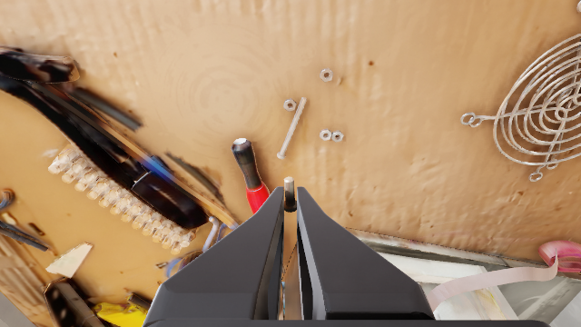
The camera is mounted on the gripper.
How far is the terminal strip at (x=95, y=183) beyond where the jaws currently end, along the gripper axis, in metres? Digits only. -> 0.062
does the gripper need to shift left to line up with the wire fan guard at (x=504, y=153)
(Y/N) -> N
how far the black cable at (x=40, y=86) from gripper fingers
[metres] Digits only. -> 0.154
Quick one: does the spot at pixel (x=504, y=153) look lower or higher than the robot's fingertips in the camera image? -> higher
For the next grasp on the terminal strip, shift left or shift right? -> left
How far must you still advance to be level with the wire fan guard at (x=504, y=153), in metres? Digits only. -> 0.064
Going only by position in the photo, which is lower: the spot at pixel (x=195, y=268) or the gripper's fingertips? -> the spot at pixel (x=195, y=268)
